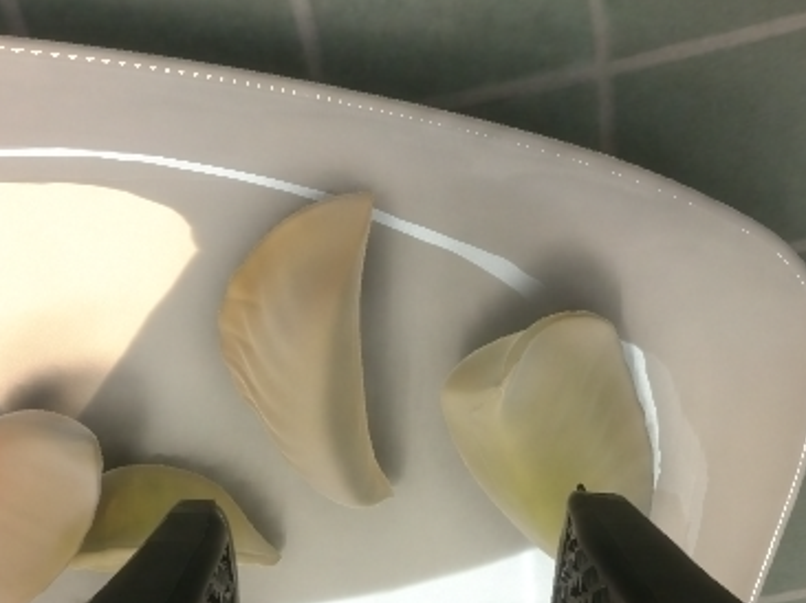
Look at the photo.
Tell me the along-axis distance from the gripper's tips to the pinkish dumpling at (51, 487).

around 7.0 cm

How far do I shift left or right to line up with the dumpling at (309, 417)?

1.1 cm left

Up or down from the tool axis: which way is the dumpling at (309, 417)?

down

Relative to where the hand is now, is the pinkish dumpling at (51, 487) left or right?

left

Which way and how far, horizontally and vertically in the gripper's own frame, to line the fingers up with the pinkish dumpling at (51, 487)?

5.7 cm left, 3.1 cm down

